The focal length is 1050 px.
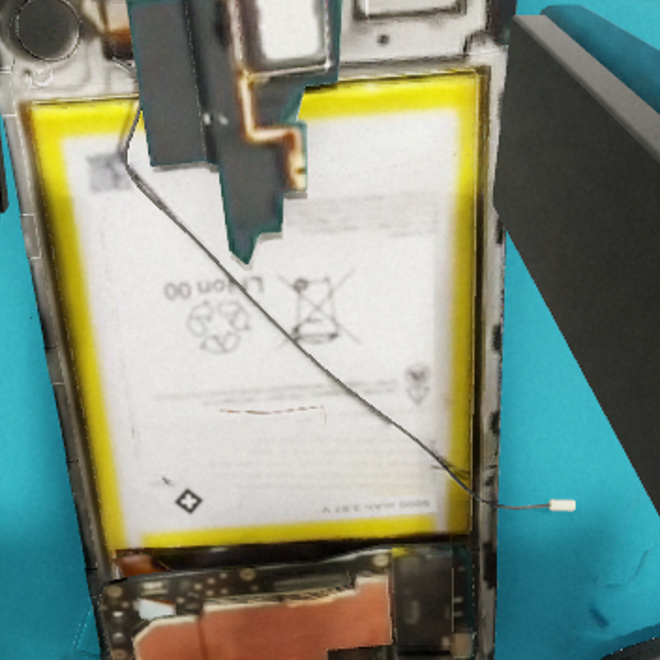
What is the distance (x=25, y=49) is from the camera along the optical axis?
0.140 meters

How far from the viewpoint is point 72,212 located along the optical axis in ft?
0.494

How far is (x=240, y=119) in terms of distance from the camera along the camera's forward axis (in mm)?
143

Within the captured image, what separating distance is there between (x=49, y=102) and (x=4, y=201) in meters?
0.041

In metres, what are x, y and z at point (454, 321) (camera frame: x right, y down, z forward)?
(0.019, -0.001, 0.163)

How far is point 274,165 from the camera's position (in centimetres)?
14.6

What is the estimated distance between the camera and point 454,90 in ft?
0.479

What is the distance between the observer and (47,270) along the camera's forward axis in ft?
0.510

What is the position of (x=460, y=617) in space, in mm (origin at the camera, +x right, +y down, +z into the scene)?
(23, 51, 190)

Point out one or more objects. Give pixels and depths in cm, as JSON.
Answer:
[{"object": "dark grey phone component", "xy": [235, 34], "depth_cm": 13.7}]

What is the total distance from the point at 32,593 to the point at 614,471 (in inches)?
4.24

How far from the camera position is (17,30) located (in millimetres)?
138

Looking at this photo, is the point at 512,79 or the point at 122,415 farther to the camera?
the point at 122,415

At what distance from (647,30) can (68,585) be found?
136mm

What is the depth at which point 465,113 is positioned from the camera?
14.8 centimetres

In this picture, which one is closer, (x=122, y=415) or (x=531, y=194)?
(x=531, y=194)

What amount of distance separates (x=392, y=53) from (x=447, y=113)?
0.037 ft
